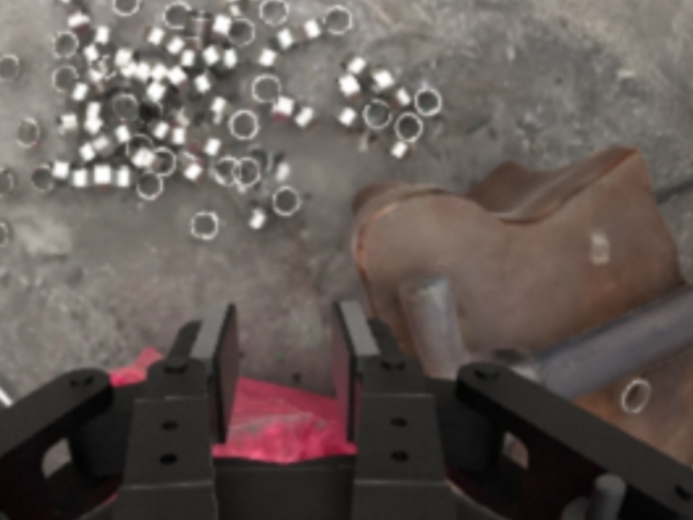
Q: From where the camera stands, is the point at [101, 103] or the point at [27, 424] closer?
A: the point at [27, 424]
Q: What is the Euclidean distance between the point at [437, 516] and the point at [80, 106]?
A: 33.7 centimetres
Q: The point at [80, 106] further away than the point at [437, 516]? Reply YES or NO.
A: YES
Q: Say the depth of the point at [158, 434].
A: 8.0 centimetres
Q: Estimate depth: the point at [460, 382].
A: 11.1 centimetres
Q: How far does the point at [387, 397] lie from the point of view of this shot?
A: 9.4 centimetres
Q: Estimate the real-world distance between the point at [158, 434] and the point at [460, 382].
A: 5.8 centimetres
